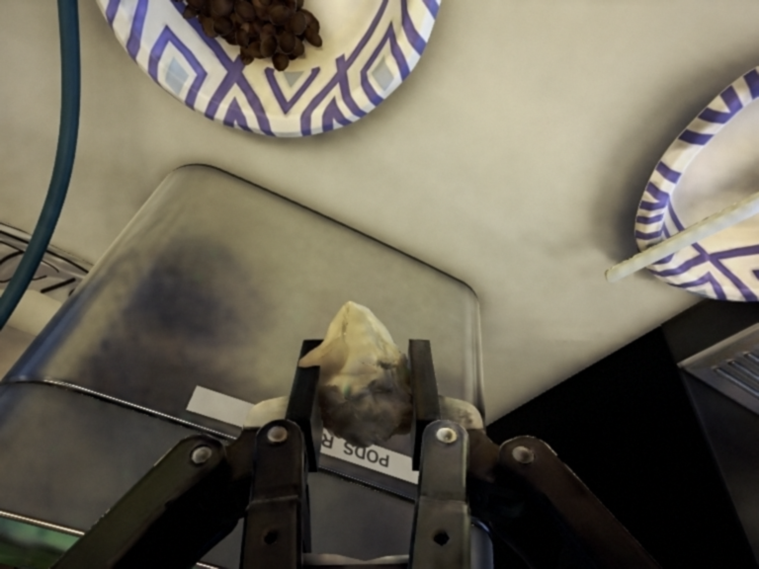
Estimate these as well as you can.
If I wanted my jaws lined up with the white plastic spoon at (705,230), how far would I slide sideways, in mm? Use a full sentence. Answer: Laterally, the white plastic spoon at (705,230) lies away from the gripper tips by 177 mm to the right.
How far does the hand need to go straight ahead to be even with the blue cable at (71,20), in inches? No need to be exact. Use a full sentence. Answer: The forward offset of the blue cable at (71,20) from the gripper's fingertips along the tool axis is 5 in.
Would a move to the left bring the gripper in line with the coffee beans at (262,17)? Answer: Yes.
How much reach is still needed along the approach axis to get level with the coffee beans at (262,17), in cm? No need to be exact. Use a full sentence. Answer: To be level with the coffee beans at (262,17), the gripper must still advance 13 cm.
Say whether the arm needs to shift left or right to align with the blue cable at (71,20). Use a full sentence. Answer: With respect to the fingers, the blue cable at (71,20) is located on the left.
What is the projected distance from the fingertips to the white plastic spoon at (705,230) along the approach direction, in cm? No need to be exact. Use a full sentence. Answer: Along the tool axis, the white plastic spoon at (705,230) sits beyond the tool tip by 10 cm.
